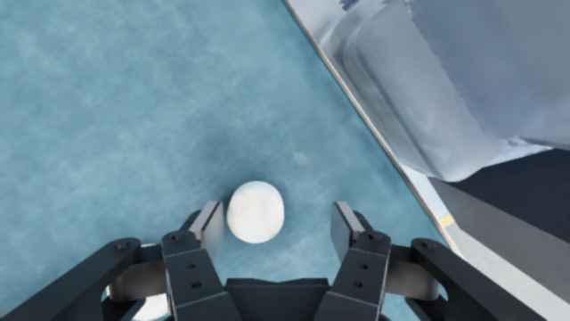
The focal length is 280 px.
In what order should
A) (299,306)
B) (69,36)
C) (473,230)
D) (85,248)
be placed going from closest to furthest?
1. (299,306)
2. (69,36)
3. (85,248)
4. (473,230)

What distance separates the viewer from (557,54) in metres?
0.192

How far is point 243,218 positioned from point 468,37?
0.252 m

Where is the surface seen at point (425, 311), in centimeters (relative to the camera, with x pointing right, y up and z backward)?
(4.9, -5.3, -9.9)

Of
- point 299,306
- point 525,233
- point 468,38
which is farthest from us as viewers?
point 525,233

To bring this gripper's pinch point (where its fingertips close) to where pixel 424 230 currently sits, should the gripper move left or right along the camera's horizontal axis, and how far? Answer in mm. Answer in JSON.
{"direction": "right", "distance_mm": 92}

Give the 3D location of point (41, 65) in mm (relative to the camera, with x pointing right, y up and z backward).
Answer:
(-129, 50, -151)

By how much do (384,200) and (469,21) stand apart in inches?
7.12

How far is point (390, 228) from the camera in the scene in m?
0.179

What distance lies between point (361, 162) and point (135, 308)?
130mm

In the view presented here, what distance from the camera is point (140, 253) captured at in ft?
0.338

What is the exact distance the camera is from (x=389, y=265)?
0.345ft

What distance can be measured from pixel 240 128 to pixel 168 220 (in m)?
0.071

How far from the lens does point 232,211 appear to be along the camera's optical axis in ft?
0.505

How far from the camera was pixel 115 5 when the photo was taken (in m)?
0.146

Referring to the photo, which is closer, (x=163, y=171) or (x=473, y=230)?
(x=163, y=171)

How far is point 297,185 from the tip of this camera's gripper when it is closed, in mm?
26

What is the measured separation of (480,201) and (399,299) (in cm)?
27.3

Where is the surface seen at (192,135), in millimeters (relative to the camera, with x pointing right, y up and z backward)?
(-52, 14, -162)

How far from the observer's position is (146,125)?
15.9cm

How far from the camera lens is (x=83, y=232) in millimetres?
171

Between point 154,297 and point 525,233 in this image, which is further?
point 525,233

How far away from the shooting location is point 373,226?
17.8 cm

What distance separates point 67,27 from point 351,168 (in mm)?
171

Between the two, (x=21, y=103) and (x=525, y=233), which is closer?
(x=21, y=103)

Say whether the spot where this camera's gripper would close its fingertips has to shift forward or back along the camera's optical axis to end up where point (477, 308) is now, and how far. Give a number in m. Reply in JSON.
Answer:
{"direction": "back", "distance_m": 0.077}

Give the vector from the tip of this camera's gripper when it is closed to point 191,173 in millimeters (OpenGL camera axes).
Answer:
(-51, 24, -12)
